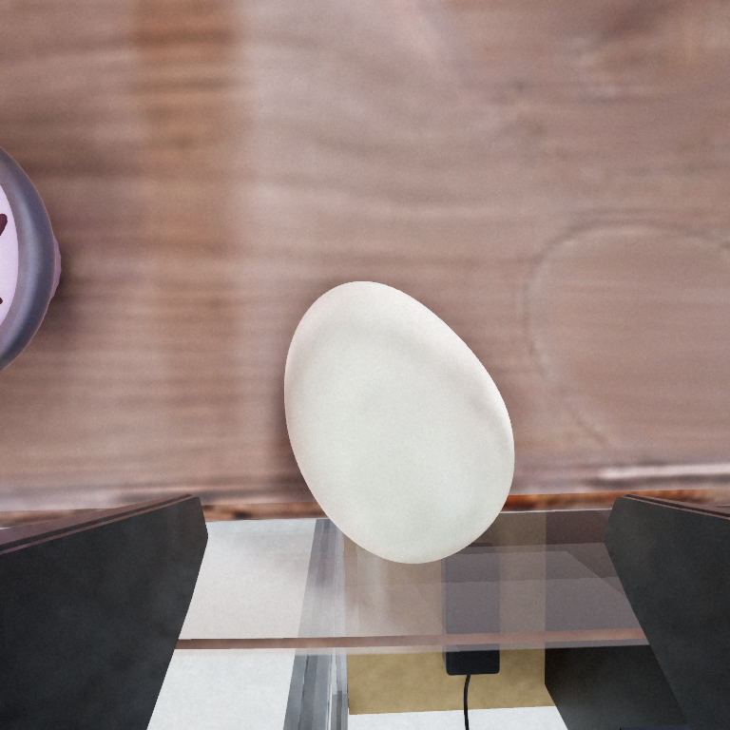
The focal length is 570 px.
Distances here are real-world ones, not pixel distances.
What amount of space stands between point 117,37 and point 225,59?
0.023 metres

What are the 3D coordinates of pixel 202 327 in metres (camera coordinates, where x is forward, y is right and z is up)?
(0.127, -0.036, 0.008)

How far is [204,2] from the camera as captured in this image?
12.0cm

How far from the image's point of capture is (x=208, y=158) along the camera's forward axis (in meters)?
0.123

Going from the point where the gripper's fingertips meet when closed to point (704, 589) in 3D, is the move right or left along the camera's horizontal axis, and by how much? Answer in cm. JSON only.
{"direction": "right", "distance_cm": 3.8}

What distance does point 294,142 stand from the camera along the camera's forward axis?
0.405 feet

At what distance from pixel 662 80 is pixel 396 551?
11.5 centimetres

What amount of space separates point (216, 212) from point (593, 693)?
57.8 centimetres

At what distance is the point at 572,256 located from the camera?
5.03 inches

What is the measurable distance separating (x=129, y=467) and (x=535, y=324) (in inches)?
3.87

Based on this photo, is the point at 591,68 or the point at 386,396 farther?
the point at 591,68

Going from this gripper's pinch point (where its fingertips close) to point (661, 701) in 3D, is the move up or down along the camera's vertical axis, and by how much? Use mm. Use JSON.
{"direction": "down", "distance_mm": 215}

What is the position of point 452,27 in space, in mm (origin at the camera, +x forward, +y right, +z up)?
(122, 19, 73)

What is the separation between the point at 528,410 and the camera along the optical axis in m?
0.131

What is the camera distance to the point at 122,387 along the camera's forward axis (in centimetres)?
12.8

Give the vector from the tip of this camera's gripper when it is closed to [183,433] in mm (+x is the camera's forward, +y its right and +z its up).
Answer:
(25, -49, 12)

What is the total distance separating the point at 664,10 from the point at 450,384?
98 mm

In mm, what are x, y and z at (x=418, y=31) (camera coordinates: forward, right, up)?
(122, 12, 72)

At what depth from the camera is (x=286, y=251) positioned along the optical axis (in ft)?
0.413

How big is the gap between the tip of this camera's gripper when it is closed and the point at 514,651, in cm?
66.1

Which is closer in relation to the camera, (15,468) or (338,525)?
(338,525)

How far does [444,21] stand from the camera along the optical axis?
12.2 cm

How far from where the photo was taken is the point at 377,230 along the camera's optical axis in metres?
0.126

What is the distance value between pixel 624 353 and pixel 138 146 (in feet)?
0.386

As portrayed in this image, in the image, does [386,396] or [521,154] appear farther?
[521,154]
